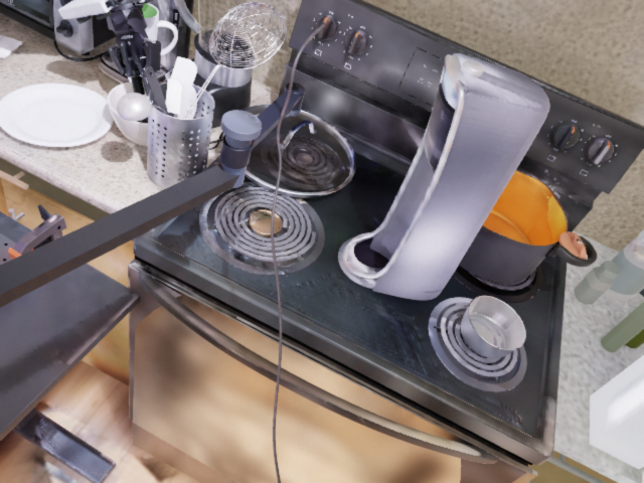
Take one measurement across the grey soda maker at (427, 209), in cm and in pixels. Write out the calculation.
Actual size ≈ 42.1 cm
Edges: (382, 292), (506, 67)
Apparent size = √((506 − 382)² + (292 − 67)²) = 257 px
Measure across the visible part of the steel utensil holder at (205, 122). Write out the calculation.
Actual size ≈ 11.5 cm
Edges: (147, 138), (210, 140)
Apparent size = √((210 − 147)² + (140 − 138)²) = 63 px
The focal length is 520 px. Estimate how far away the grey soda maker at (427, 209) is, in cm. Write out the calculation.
Distance from the camera = focal length × actual size ÷ apparent size = 520 × 42.1 ÷ 257 = 85.2 cm
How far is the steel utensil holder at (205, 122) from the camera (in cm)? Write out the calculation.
Distance from the camera = focal length × actual size ÷ apparent size = 520 × 11.5 ÷ 63 = 94.9 cm
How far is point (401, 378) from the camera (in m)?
0.83
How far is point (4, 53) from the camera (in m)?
1.20
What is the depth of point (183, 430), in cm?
124.6
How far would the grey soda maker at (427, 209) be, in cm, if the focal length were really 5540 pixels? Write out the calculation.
Distance from the camera = focal length × actual size ÷ apparent size = 5540 × 42.1 ÷ 257 = 907.5 cm
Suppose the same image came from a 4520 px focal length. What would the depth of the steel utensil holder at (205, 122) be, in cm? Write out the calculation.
Distance from the camera = focal length × actual size ÷ apparent size = 4520 × 11.5 ÷ 63 = 825.1 cm
